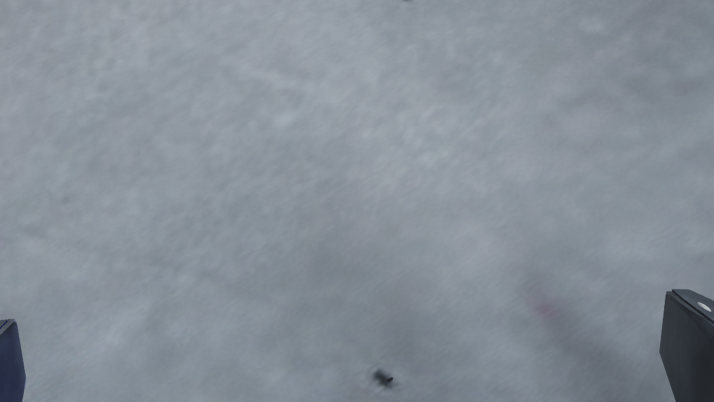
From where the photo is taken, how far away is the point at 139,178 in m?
0.273

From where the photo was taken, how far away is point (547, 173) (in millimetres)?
255

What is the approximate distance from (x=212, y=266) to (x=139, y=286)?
0.067ft

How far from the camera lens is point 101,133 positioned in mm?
284

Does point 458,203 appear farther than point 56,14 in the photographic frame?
No

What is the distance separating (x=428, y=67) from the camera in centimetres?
27.8

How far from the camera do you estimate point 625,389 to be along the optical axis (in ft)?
0.732

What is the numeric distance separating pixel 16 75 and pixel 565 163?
0.563 ft

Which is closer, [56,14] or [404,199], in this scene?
[404,199]

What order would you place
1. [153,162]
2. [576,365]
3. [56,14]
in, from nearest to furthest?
1. [576,365]
2. [153,162]
3. [56,14]

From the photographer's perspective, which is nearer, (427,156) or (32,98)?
(427,156)

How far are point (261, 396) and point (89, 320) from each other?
53 millimetres

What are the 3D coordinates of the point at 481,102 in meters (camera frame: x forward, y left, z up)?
(0.269, -0.035, 0.028)

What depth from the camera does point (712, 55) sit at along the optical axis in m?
0.266

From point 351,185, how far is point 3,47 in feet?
0.425

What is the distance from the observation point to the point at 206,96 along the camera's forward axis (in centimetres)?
28.5

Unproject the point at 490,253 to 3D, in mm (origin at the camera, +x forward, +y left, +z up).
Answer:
(246, -34, -13)

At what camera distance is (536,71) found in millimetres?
272

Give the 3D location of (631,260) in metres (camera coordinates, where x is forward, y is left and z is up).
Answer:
(0.239, -0.068, -0.015)

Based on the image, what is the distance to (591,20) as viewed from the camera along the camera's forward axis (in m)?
0.278

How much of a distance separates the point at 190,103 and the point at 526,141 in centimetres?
9.9

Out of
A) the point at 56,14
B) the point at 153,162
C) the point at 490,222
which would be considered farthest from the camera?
the point at 56,14

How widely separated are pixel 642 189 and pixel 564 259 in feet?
0.093
